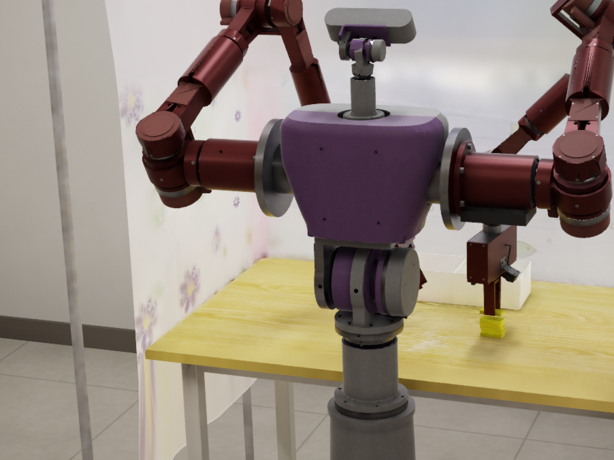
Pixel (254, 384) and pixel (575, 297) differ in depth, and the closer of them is pixel (575, 297).
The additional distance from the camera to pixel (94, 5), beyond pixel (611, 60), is 2.1m.
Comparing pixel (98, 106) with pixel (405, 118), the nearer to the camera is pixel (405, 118).
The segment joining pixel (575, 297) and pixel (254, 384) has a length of 1.7m.
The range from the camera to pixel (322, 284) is 2.6m.
